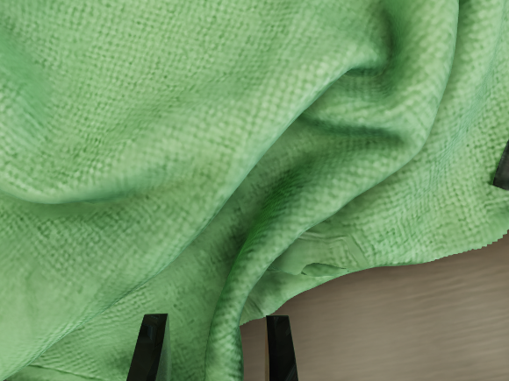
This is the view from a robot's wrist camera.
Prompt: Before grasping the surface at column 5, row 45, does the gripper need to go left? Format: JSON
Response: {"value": true}

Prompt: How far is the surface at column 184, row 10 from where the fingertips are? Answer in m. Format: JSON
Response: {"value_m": 0.096}

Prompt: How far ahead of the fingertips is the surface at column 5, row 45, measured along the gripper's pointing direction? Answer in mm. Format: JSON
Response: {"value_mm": 12}

